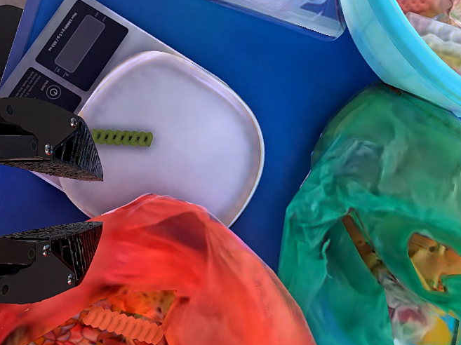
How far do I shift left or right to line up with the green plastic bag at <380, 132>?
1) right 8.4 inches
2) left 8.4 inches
1
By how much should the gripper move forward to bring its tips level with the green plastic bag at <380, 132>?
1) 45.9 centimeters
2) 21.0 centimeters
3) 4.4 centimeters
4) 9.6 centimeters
4
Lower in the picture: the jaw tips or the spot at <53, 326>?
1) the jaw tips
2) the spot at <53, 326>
2
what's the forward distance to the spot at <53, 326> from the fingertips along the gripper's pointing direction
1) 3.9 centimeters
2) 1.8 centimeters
2
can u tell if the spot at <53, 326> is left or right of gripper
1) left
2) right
1
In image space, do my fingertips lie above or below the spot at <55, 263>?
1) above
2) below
1
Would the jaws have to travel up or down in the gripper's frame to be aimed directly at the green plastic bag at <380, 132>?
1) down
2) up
2
